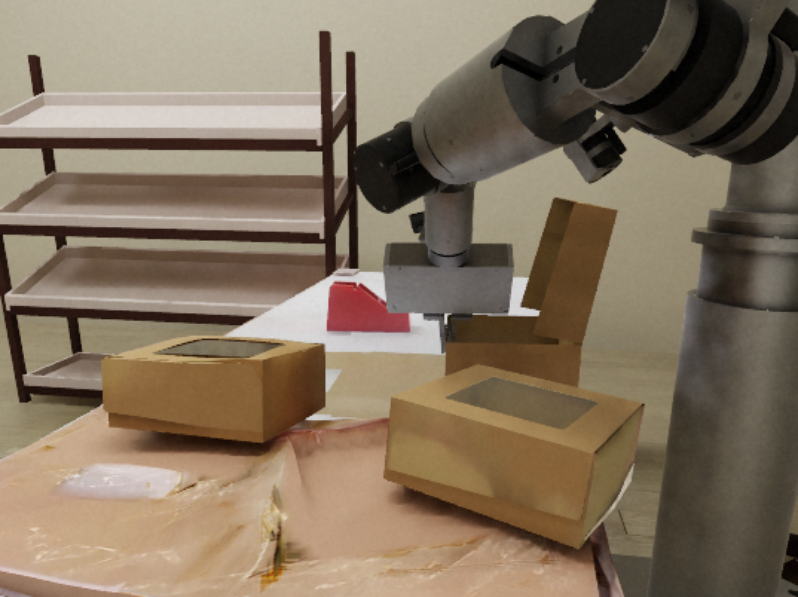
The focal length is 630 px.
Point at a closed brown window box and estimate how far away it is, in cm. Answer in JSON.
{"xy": [207, 367], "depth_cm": 54.8}
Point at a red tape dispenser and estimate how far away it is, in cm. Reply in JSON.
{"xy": [367, 311], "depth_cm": 117.0}
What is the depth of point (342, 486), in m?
0.519
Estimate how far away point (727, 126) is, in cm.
39.3
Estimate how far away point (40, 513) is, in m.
0.480
